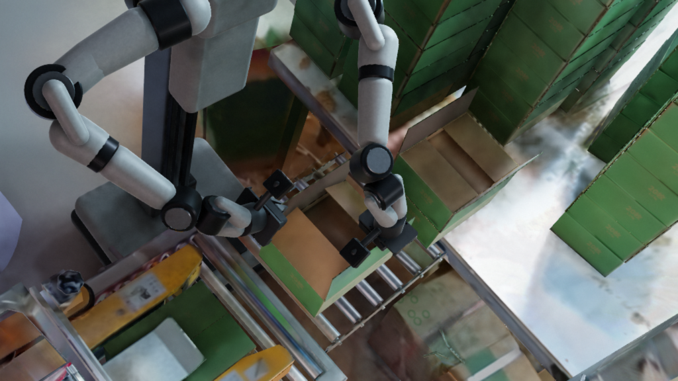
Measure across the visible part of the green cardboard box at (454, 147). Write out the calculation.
Physical size ≈ 21.9 cm
Endpoints: (430, 115), (488, 192)
Apparent size = sqrt((488 - 430)^2 + (192 - 115)^2) = 96 px
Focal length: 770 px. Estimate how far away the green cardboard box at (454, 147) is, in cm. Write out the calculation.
Distance from the camera = focal length * physical size / apparent size = 770 * 21.9 / 96 = 175.7 cm
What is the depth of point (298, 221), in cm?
156.6
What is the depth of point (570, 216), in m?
1.890
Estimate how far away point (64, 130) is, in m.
1.227
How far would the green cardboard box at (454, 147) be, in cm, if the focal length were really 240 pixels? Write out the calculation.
Distance from the camera = focal length * physical size / apparent size = 240 * 21.9 / 96 = 54.8 cm
